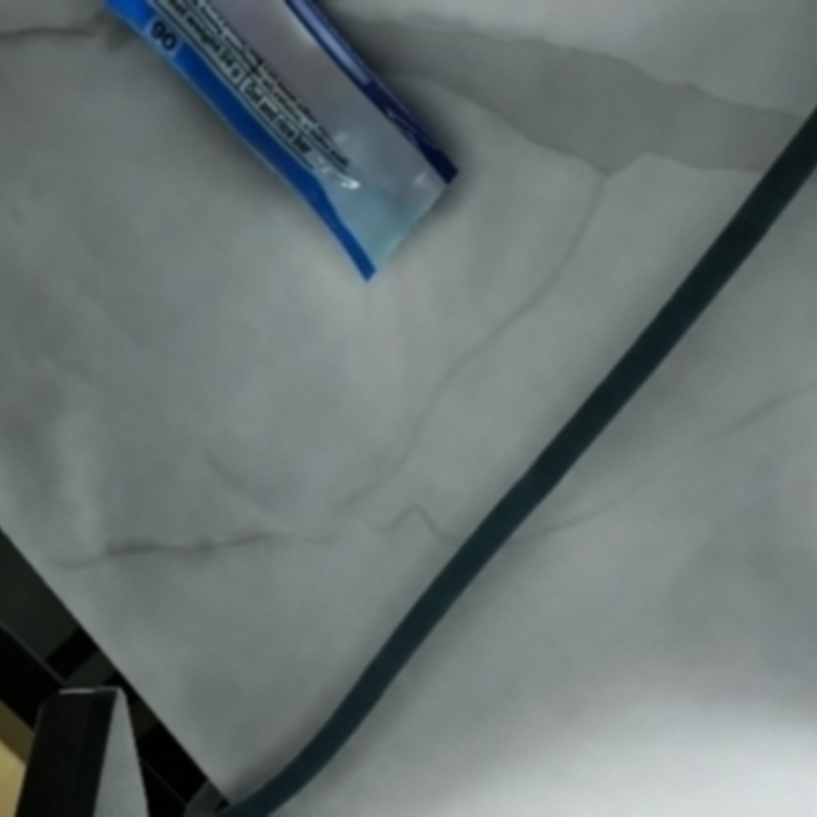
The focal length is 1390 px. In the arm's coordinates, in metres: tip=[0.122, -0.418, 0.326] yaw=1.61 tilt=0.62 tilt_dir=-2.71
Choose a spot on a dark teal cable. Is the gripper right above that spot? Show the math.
Dark teal cable: at (811, 131)
Spot straight below the gripper: (692, 372)
Error right in the image ≈ 0.027 m
Error up in the image ≈ 0.060 m
Image right, in the arm's axes = (cos(yaw), sin(yaw)) = (cos(1.61), sin(1.61)) = (-0.039, 0.999)
Image up, in the arm's axes = (-sin(yaw), cos(yaw)) = (-0.999, -0.039)
Move = error right · image right + error up · image up = 0.027 · (-0.039, 0.999) + 0.060 · (-0.999, -0.039) = (-0.061, 0.025) m
Goal = tip + move = (0.122, -0.418) + (-0.061, 0.025) = (0.061, -0.393) m
Length of the move = √((-0.061)² + 0.025²) = 0.066 m
Lined up (within 0.02 m)? 0.066 ≥ 0.02, so no
